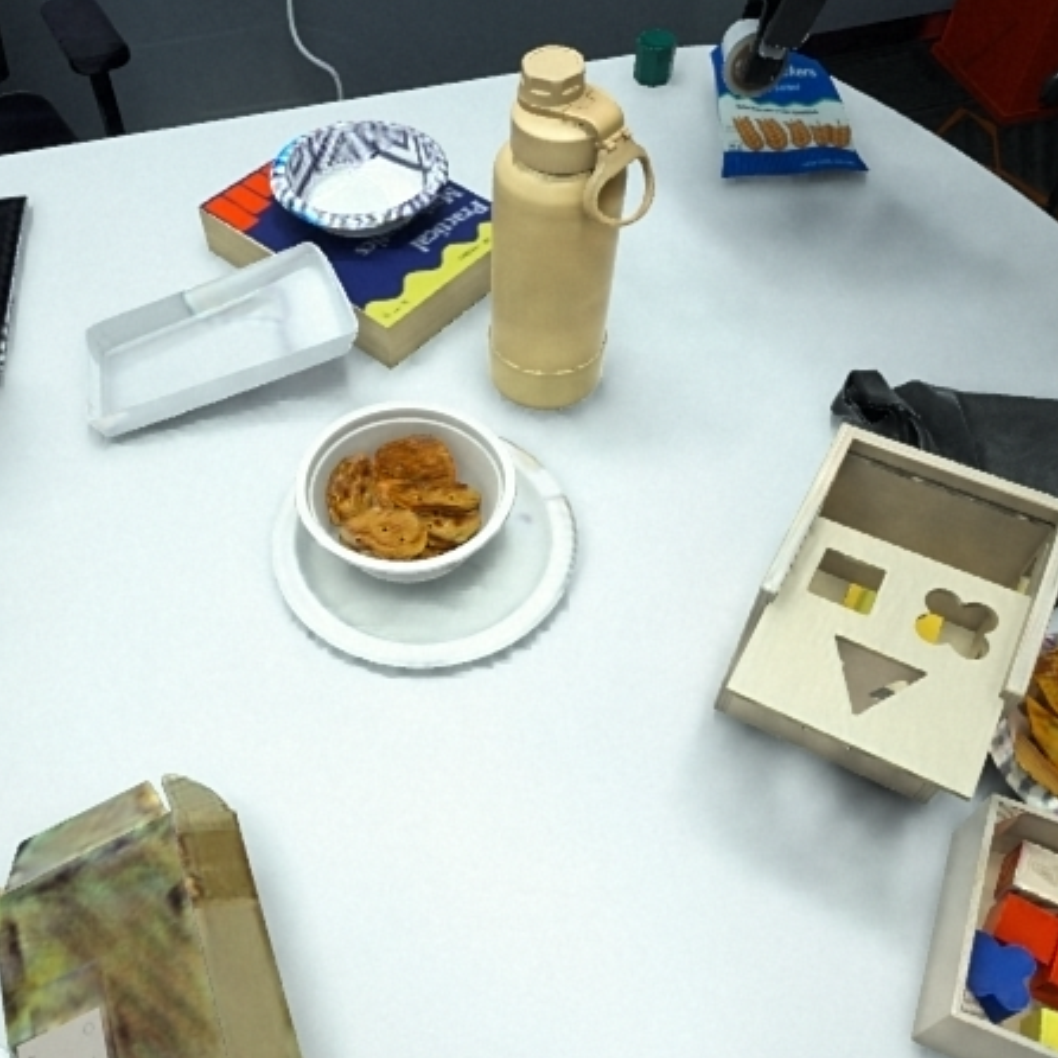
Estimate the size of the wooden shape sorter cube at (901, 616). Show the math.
Actual span: about 19.4 cm
Edges: (842, 766), (962, 464)
Span in pixels = sqrt((962 - 842)^2 + (766 - 464)^2) = 325 px
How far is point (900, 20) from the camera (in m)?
2.373
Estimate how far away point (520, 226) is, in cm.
71.5
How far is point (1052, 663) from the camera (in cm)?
65.4
